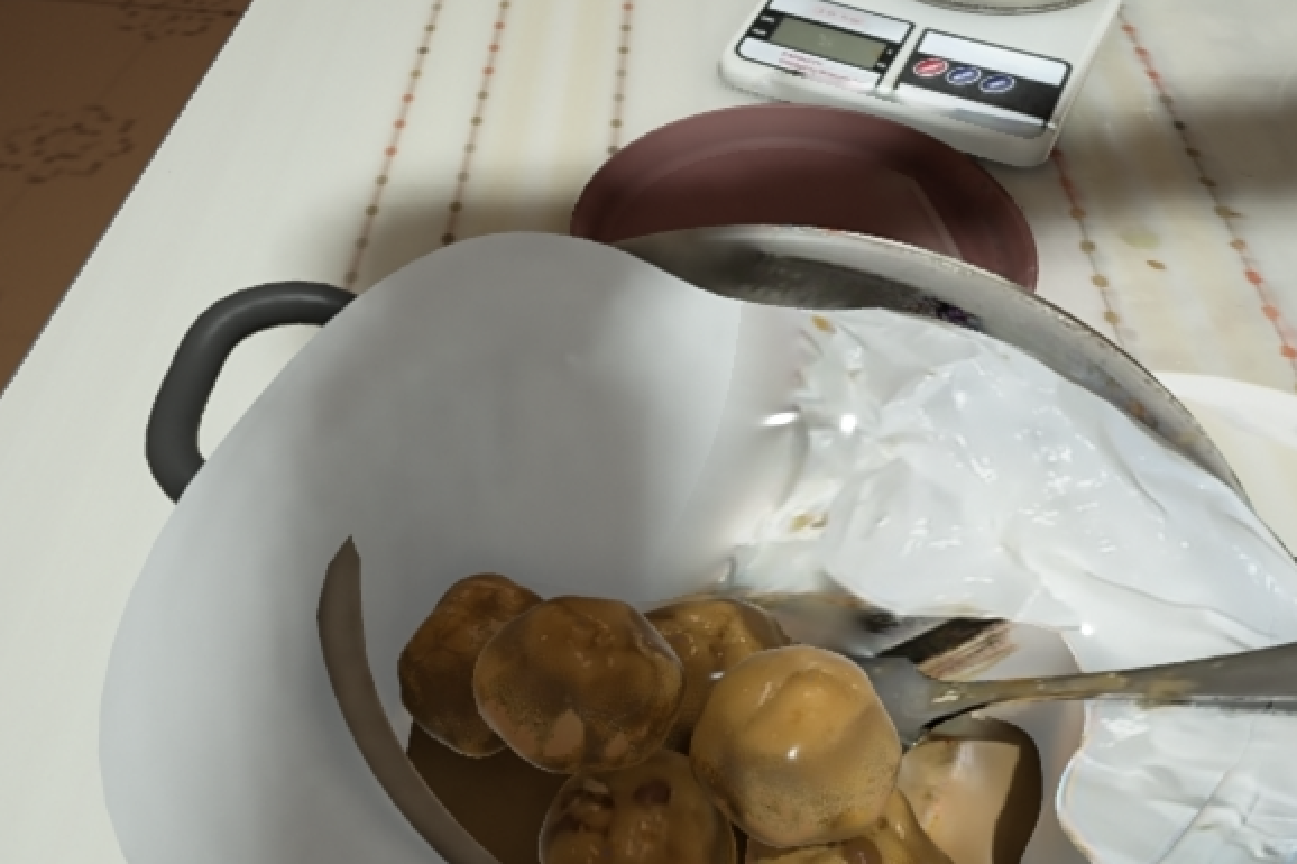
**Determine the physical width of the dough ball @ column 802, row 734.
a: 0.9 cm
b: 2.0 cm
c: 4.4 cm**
c

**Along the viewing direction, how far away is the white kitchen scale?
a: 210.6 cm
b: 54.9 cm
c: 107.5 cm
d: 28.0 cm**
b

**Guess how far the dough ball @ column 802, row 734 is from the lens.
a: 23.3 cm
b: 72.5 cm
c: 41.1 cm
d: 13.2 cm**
a

